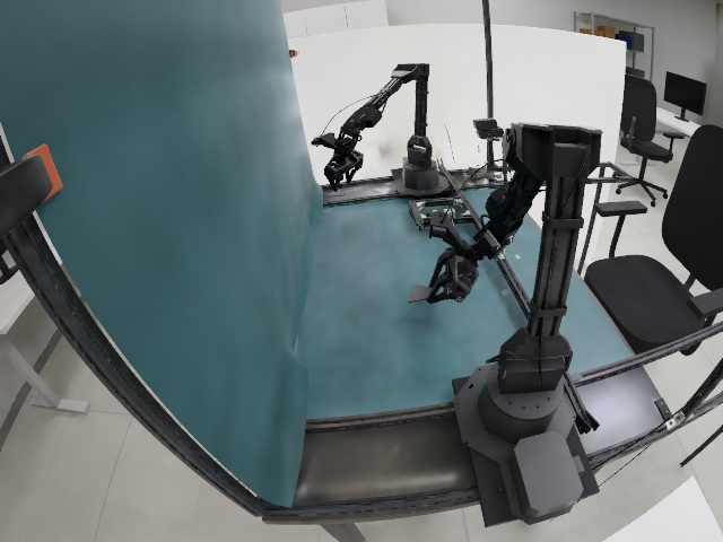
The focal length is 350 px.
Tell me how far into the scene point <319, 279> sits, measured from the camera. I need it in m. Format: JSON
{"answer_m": 0.927}
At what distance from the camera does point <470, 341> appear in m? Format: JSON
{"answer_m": 0.693}
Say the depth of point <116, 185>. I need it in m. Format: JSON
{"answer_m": 0.230}
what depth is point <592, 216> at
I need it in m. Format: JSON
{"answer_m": 1.527}
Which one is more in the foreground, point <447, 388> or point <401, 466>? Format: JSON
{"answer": "point <401, 466>"}
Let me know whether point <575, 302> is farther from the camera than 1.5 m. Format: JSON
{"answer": false}
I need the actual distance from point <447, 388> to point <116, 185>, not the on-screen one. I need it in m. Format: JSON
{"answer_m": 0.592}
